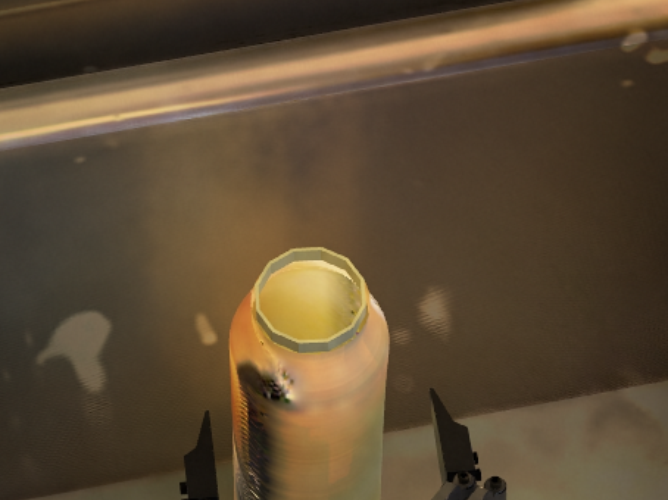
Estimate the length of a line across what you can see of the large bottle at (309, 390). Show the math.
Actual span ≈ 6.4 cm
Opposite edges: (231, 390), (385, 390)
Span in the image = 385 - 231 = 154 px
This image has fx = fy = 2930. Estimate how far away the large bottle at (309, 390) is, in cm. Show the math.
Depth = focal length × actual span / span in the image = 2930 × 6.4 / 154 = 121.8 cm
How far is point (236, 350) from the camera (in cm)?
120.2
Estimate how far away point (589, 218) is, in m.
1.320
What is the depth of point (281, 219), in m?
1.261
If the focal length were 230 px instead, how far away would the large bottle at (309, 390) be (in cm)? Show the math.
Depth = focal length × actual span / span in the image = 230 × 6.4 / 154 = 9.6 cm
